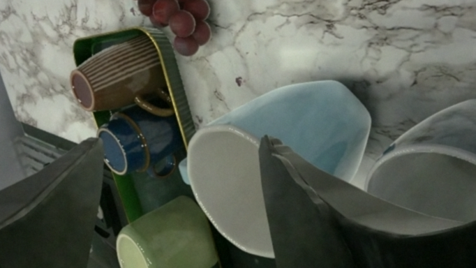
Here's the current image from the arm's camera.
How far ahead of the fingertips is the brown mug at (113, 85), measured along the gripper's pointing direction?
17 cm
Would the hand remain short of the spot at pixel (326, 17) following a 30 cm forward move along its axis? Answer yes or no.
no
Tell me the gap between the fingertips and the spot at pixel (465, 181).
19 cm
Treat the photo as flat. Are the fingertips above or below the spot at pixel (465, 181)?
above
